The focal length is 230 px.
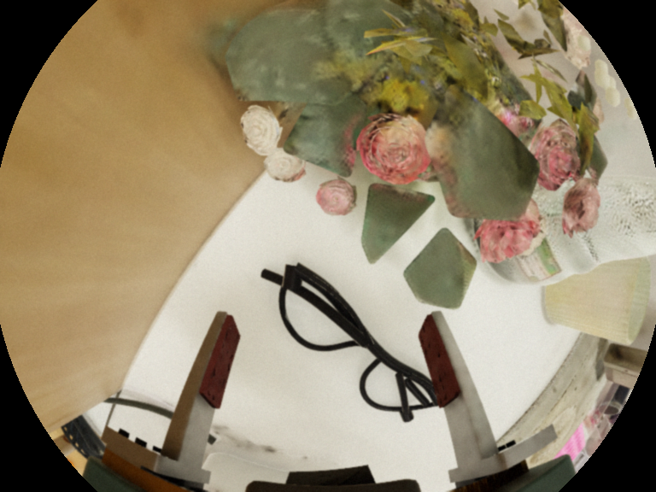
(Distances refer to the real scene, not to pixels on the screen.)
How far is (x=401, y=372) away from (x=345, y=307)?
0.052 metres

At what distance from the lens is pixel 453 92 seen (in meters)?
0.033

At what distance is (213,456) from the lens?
4.55 inches

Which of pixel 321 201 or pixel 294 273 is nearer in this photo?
pixel 321 201

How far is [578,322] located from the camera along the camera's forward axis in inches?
3.59

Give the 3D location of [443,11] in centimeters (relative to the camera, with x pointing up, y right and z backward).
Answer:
(8.8, 4.4, -4.7)

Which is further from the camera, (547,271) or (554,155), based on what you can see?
(547,271)

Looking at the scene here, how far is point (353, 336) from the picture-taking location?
0.114m

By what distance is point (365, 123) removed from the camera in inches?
2.92

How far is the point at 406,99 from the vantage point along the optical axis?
2.58 inches

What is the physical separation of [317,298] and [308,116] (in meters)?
0.087

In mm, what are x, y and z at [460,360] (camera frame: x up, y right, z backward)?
(-44, 51, -72)

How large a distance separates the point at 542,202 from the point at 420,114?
3.01 inches

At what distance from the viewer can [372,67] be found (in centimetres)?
6.2

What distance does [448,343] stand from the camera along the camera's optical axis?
0.259 feet

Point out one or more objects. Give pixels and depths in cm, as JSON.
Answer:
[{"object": "black cable", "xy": [149, 407], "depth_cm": 11.9}, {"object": "black glasses", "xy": [299, 316], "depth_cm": 12.6}, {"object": "artificial flower bouquet", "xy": [430, 57], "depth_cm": 5.7}]

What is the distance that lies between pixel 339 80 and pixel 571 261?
0.125 metres
